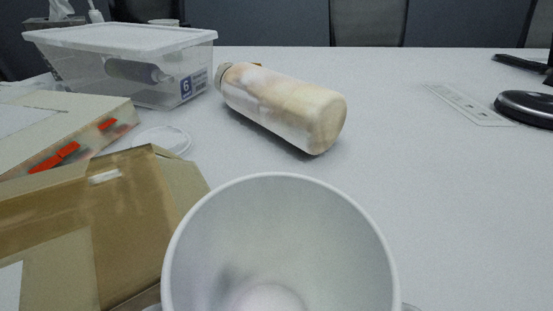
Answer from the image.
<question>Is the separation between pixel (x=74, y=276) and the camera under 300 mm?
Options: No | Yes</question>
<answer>Yes</answer>
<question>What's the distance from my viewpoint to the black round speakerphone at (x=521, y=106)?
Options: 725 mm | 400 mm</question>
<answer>400 mm</answer>
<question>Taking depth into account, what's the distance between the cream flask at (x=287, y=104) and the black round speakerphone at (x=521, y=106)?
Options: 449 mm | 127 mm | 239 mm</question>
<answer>449 mm</answer>
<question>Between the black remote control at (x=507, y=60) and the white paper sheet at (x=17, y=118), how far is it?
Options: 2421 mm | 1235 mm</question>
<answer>1235 mm</answer>
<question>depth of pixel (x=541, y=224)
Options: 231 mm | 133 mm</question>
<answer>231 mm</answer>
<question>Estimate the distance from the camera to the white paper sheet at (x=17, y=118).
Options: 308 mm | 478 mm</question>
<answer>308 mm</answer>
